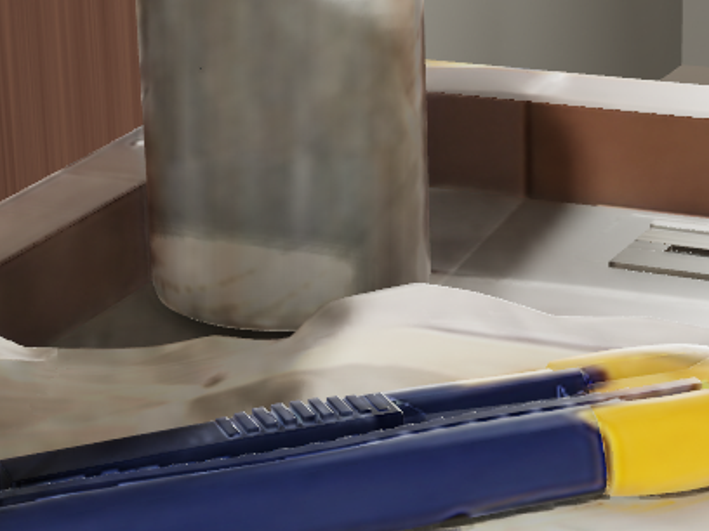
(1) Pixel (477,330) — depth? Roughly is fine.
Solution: 16 in.
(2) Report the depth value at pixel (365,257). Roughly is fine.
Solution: 19 in.
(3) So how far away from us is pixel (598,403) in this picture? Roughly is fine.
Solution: 15 in.
